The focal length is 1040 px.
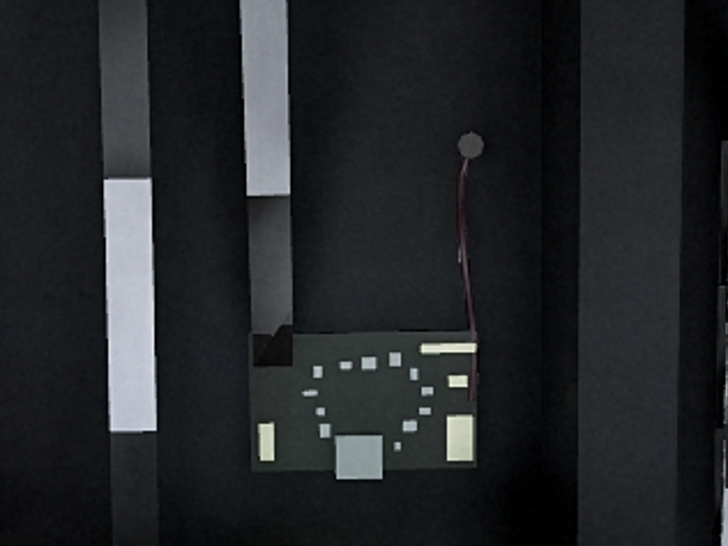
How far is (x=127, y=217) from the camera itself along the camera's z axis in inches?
5.44

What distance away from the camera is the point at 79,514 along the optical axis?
0.550 feet

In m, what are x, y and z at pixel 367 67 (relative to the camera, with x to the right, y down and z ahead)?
(0.000, -0.032, 0.158)

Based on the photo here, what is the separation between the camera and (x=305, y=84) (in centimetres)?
15.8

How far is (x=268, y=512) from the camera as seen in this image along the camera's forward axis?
0.170 metres

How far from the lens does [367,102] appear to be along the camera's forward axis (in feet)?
0.522

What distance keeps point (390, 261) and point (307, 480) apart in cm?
3.8

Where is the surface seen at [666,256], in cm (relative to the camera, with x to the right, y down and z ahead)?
(4.1, -0.2, 14.6)

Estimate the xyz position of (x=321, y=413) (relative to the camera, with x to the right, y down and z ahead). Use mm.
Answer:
(-7, 22, 165)

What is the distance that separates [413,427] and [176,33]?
0.072 metres

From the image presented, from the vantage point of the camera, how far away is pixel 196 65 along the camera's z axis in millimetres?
156

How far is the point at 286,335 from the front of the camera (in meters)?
0.162

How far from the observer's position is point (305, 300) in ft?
0.538

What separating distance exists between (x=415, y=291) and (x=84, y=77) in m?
0.062

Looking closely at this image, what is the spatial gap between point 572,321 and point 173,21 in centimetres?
7.4

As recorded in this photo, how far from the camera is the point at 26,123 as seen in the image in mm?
155
